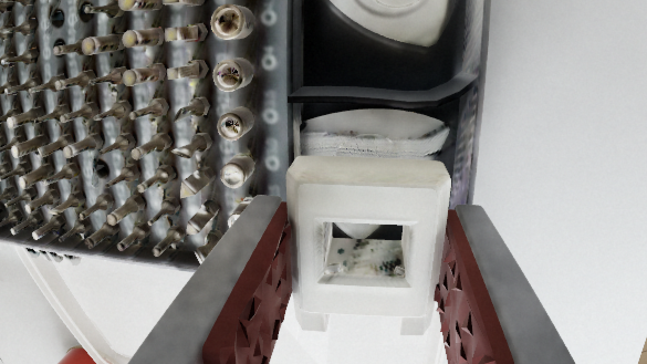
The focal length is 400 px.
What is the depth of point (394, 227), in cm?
10.7
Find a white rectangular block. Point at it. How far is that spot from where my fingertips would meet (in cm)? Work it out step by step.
Where the fingertips would meet: at (366, 245), depth: about 7.5 cm
White rectangular block: at (346, 272), depth: about 6.9 cm
Forward = object depth - fingertip depth = 6.9 - 7.5 = -0.6 cm
Right of the fingertips: about -0.3 cm
Down from the fingertips: about 0.4 cm
Total distance = sqrt(forward^2 + right^2 + down^2) = sqrt((-0.6)^2 + (-0.3)^2 + 0.4^2) = 0.8 cm
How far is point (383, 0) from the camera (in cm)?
8.5
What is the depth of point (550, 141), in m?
0.130
